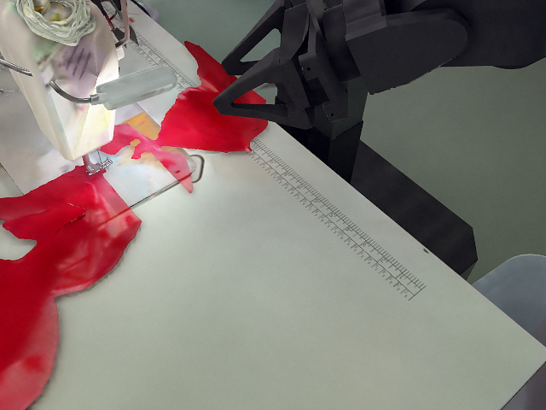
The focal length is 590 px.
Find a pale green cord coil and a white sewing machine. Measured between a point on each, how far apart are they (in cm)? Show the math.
Pale green cord coil: at (78, 18), depth ≈ 48.9 cm
White sewing machine: at (67, 114), depth ≈ 55.2 cm
Difference in the image plane ≈ 7.6 cm
Depth difference = 55.2 − 48.9 = 6.3 cm
Distance = √(difference in the image plane² + depth difference²) = √(7.6² + 6.3²) = 9.9 cm
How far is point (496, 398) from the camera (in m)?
0.52
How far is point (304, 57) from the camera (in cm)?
41.0
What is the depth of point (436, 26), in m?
0.40
